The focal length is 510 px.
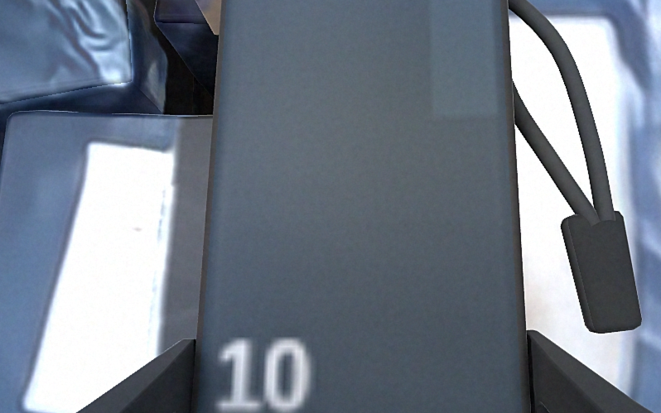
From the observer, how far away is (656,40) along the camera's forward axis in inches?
8.91

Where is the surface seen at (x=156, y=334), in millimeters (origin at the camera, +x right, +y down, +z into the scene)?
(-127, 95, 388)

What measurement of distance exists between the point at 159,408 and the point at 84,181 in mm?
371

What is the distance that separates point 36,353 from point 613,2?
0.436 meters

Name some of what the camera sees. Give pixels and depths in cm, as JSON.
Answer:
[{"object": "power bank", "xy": [395, 208], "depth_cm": 10.5}]

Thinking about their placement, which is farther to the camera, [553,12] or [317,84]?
[553,12]

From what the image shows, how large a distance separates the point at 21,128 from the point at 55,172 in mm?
50

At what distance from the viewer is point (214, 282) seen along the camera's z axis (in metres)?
0.108

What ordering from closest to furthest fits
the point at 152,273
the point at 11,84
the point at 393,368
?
the point at 393,368
the point at 152,273
the point at 11,84

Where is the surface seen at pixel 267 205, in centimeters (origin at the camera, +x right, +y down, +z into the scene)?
(-1.3, 0.0, 10.9)

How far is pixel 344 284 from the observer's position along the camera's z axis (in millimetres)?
103

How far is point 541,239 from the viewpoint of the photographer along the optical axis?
21.4 centimetres

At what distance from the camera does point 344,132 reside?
0.361 ft

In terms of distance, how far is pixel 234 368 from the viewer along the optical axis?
0.104 metres

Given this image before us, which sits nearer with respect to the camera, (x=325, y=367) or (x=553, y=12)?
(x=325, y=367)

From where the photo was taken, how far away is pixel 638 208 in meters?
0.210

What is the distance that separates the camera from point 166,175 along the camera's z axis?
0.418 metres
